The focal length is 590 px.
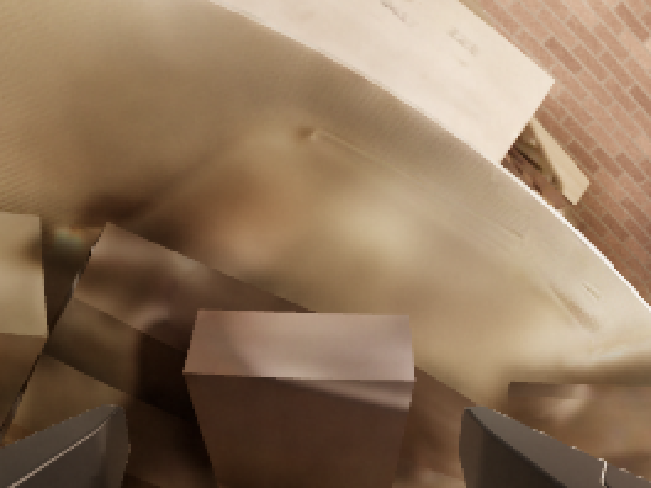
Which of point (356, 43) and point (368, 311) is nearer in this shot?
point (368, 311)

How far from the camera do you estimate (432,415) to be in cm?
17.7

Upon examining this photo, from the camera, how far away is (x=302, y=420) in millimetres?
112

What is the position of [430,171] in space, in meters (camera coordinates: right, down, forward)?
(0.027, -0.019, 0.149)

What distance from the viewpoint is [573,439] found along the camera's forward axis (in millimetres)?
175

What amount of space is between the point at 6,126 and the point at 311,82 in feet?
0.233

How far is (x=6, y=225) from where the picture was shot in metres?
0.127

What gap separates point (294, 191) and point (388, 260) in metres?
0.036

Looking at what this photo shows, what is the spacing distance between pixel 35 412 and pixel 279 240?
0.079 m

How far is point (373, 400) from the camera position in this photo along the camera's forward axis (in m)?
0.107

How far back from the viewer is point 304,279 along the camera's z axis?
17.2cm

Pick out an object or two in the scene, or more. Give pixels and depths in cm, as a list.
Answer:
- wooden block (309, 425): 11.3 cm

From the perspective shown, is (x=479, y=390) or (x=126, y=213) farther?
(x=479, y=390)

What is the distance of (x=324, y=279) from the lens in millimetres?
172

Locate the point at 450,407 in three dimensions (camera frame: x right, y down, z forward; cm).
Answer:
(4.1, 5.4, 18.5)

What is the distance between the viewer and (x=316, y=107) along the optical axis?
0.444 ft

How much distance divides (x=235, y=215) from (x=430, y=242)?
5.5 centimetres

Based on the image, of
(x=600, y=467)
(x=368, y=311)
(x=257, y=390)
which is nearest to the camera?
(x=600, y=467)
